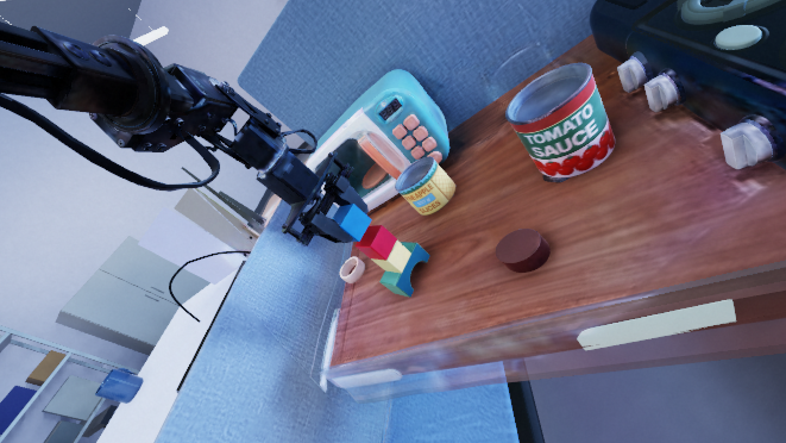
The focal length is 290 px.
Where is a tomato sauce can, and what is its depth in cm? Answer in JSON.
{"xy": [553, 119], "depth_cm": 24.8}
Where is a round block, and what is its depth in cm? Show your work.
Position in the image: (519, 251)
Endpoints: (506, 267), (539, 234)
Span in the image = sqrt((539 - 506)^2 + (267 - 234)^2) = 47 px
True span: about 4.0 cm
Distance from the camera = focal length * true span / span in the image = 290 * 4.0 / 47 = 24.7 cm
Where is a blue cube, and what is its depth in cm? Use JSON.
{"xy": [354, 216], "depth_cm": 30.0}
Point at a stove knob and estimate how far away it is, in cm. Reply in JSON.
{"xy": [659, 100], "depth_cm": 25.1}
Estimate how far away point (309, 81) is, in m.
0.488
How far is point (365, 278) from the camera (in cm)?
44.0
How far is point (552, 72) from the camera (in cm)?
27.3
